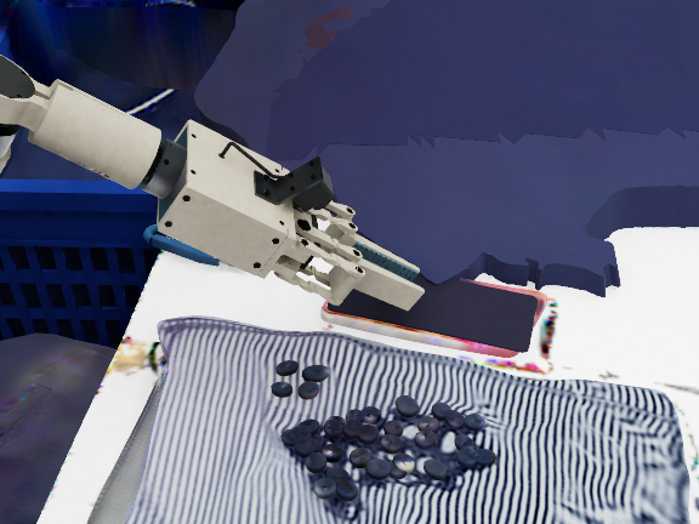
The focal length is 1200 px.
- 3D dist the navy jacket located at (x=547, y=198) to pixel (x=204, y=493): 390 mm
- camera range to pixel (x=311, y=440): 765 mm
- pixel (x=311, y=440) → pixel (x=73, y=387) length: 225 mm
- distance from camera to the navy jacket located at (x=547, y=198): 965 mm
- measured depth of pixel (x=204, y=493): 731 mm
- pixel (x=430, y=165) z distance from camera: 988 mm
- foreground pick, pixel (x=73, y=387) vs pixel (x=154, y=428): pixel (x=154, y=428)
